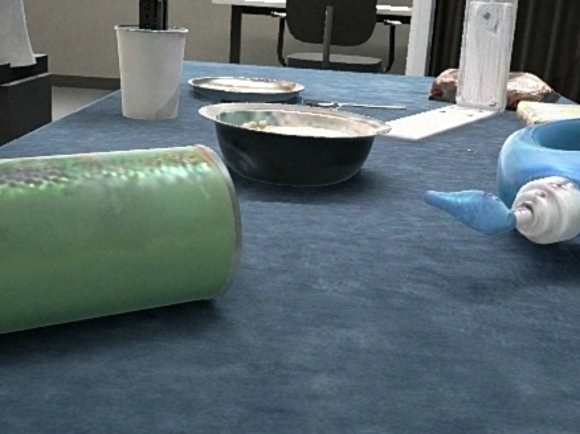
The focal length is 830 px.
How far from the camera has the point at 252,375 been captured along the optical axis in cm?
29.4

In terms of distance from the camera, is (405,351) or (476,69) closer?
(405,351)

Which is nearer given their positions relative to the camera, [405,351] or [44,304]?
[44,304]

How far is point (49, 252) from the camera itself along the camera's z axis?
0.953ft

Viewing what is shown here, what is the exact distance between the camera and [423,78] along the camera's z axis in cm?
130.3

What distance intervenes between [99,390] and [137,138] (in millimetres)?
446

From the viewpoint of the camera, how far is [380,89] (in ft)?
3.724

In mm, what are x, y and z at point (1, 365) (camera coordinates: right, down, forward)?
(-101, 52, 291)

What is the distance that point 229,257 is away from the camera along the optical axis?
331 mm

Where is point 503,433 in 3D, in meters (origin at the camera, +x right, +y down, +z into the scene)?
(0.069, 0.070, 0.265)

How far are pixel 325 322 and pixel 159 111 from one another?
1.605 feet

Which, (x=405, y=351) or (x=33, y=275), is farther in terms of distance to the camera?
(x=405, y=351)

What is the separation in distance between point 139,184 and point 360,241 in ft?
0.566

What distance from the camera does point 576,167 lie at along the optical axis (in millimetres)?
427

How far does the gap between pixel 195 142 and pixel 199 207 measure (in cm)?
38.4

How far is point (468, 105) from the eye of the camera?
963 millimetres

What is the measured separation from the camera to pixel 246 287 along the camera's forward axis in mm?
377
